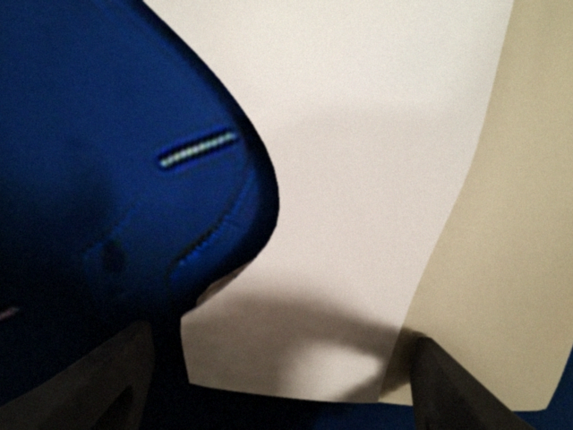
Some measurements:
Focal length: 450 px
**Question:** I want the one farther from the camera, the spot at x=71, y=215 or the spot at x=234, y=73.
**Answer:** I think the spot at x=71, y=215.

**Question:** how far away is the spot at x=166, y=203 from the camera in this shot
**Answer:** The camera is 4.0 inches from the spot at x=166, y=203.

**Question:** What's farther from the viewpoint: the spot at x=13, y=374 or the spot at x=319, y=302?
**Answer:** That would be the spot at x=13, y=374.

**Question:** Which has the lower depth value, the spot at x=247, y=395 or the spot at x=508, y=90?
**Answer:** It's the spot at x=508, y=90.

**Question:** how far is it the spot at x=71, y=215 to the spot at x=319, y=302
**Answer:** About 2.4 inches apart.

